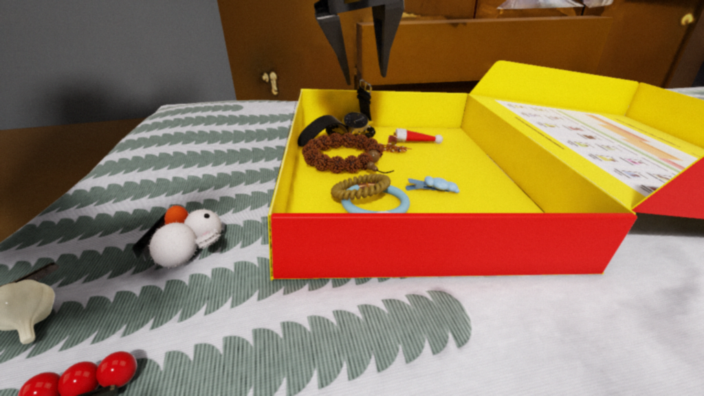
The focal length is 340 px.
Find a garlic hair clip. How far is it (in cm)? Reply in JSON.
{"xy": [22, 316], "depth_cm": 21.2}
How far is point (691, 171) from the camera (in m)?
0.229
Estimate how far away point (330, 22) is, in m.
0.322
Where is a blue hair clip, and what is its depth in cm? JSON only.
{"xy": [435, 185], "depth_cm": 35.9}
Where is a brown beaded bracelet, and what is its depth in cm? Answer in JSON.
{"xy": [366, 158], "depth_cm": 39.1}
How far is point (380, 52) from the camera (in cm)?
38.3
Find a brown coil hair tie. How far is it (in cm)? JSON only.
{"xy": [337, 189], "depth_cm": 33.1}
